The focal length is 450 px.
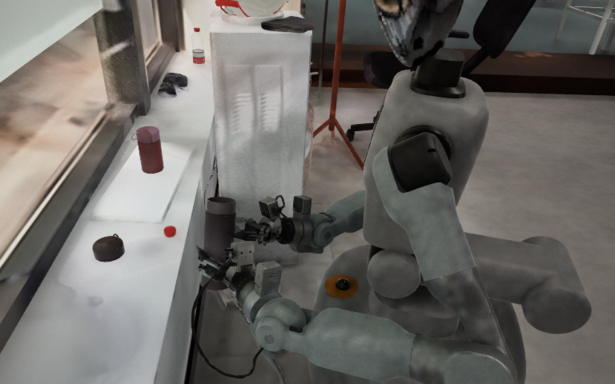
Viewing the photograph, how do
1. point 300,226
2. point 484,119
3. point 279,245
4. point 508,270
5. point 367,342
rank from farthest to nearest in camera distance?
point 279,245 → point 300,226 → point 508,270 → point 484,119 → point 367,342

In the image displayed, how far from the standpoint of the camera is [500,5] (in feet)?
7.22

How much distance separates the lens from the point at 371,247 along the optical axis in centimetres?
109.7

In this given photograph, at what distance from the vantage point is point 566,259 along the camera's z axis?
1.07 meters

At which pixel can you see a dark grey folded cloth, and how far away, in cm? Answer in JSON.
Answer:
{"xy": [300, 26], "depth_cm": 121.2}

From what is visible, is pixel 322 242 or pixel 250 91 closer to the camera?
pixel 322 242

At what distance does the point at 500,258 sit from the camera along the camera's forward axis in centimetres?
104.6

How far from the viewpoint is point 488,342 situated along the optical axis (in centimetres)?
69.9

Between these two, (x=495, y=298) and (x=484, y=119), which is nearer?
(x=484, y=119)

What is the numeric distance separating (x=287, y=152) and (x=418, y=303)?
2.019 ft

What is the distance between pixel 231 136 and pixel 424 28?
72.3 centimetres

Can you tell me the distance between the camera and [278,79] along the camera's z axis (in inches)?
50.82

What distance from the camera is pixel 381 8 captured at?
817 millimetres

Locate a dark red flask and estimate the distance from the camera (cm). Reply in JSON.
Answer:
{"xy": [154, 162], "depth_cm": 137.7}

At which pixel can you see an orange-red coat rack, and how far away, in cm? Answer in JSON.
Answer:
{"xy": [331, 122], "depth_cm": 233.8}

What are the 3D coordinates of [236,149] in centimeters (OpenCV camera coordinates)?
(-22.0, -13.3, 138.8)

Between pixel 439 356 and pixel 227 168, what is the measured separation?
922 mm

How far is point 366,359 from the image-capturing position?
0.73 meters

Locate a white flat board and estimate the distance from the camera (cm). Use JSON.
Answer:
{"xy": [134, 204], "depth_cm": 125.4}

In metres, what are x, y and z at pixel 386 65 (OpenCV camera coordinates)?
(0.407, -0.655, 2.309)

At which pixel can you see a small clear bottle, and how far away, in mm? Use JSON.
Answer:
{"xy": [195, 44], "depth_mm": 2335}

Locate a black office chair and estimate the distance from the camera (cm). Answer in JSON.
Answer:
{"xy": [492, 41], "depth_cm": 215.5}

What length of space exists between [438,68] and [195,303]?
61.8 cm
